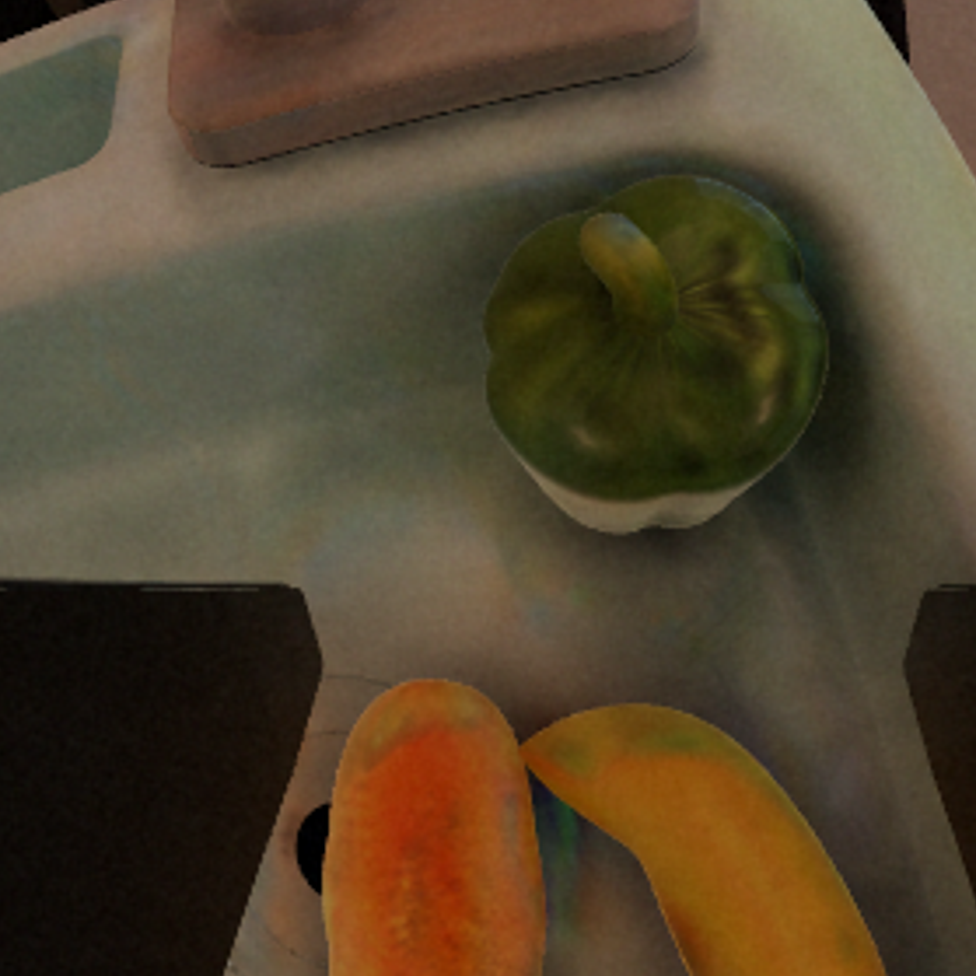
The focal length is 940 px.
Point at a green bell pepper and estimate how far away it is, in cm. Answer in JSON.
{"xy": [676, 334], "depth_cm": 11.7}
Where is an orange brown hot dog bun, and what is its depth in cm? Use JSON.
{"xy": [449, 876], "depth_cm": 12.1}
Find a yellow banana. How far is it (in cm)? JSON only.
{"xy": [753, 967], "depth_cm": 11.2}
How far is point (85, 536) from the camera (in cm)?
16.6
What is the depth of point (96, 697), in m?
0.05
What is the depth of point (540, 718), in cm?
15.3
